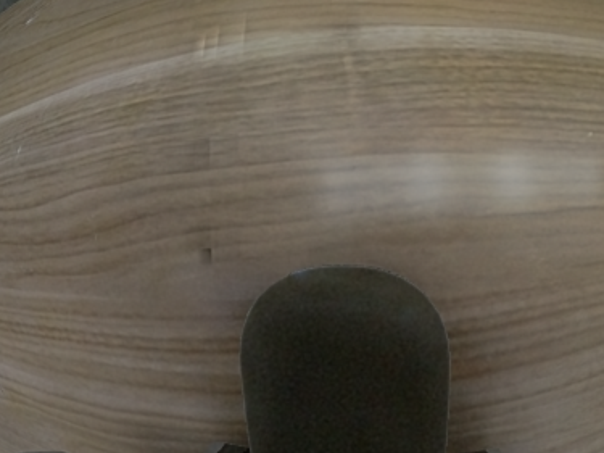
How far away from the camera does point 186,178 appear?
0.142 meters

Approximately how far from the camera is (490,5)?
0.391 ft

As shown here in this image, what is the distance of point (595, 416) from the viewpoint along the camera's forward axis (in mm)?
101

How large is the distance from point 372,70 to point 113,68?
13.0 centimetres

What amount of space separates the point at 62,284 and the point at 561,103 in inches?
9.58

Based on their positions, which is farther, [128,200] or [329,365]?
[128,200]

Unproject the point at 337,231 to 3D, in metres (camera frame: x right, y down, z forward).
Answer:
(0.013, 0.002, 0.128)

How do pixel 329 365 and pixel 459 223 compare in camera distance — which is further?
pixel 459 223

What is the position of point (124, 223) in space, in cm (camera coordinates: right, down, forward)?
(-7.9, -0.1, 14.8)

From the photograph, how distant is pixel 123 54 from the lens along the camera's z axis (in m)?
0.156

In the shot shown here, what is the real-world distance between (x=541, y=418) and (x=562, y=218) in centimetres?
8.2

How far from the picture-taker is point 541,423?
10.7 centimetres

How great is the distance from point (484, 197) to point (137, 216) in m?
0.140

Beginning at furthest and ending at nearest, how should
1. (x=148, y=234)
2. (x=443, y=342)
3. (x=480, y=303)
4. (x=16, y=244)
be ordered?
(x=16, y=244) → (x=148, y=234) → (x=480, y=303) → (x=443, y=342)

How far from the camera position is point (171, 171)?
14.4 centimetres

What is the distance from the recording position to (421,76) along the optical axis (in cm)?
12.4

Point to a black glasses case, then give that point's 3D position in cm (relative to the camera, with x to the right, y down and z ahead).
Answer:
(385, 376), at (2.1, 4.0, 8.8)

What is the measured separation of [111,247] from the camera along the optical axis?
0.489ft
